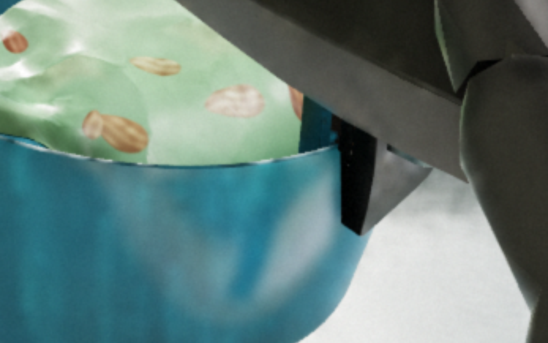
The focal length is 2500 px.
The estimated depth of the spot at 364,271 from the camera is 539 millimetres.
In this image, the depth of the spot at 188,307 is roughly 439 millimetres.
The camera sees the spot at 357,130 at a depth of 426 millimetres.
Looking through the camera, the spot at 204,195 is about 424 millimetres away.
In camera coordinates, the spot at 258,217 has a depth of 432 millimetres.
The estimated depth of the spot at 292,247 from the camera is 442 millimetres.
